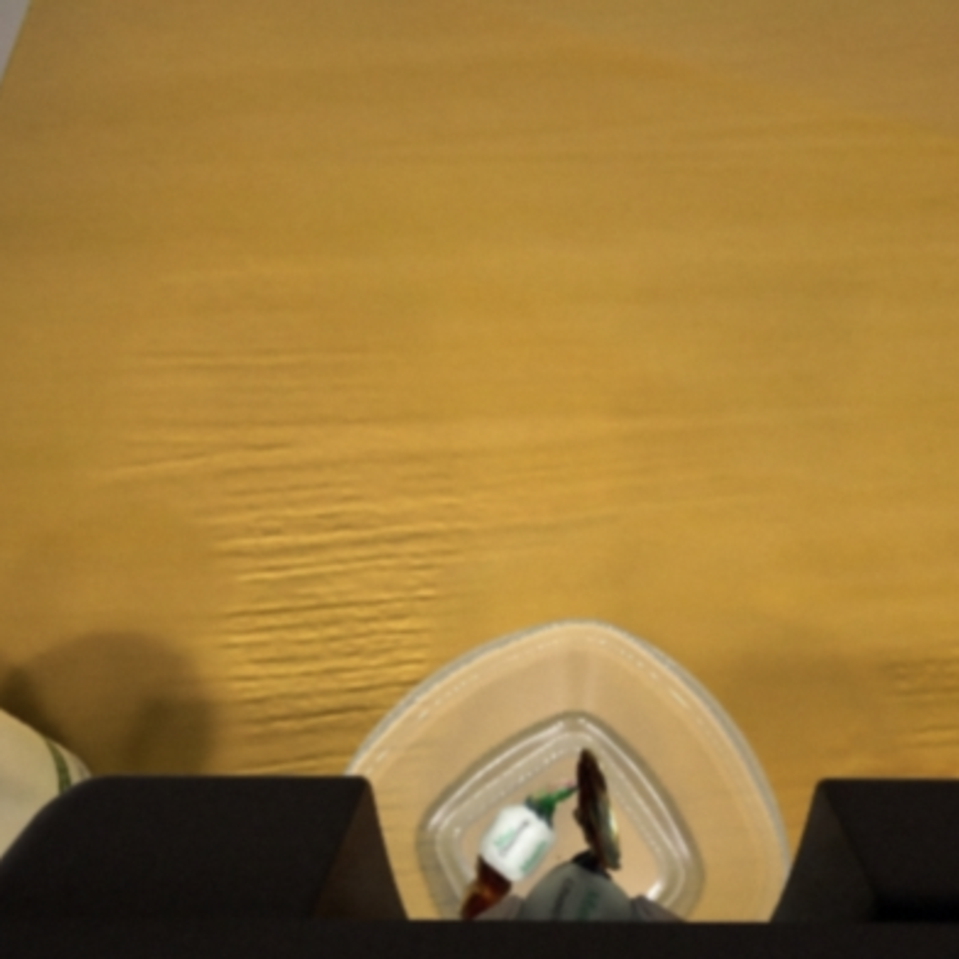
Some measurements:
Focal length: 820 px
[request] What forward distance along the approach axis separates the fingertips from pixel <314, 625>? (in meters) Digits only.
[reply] 0.172
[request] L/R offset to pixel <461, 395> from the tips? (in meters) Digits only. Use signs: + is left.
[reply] 0.051
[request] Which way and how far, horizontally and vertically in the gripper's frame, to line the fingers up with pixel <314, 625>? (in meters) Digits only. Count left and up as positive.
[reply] (0.103, -0.043)
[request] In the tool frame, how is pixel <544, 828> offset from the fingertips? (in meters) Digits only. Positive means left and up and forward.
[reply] (0.009, -0.077, 0.099)
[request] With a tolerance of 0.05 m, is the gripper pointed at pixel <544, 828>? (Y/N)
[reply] N
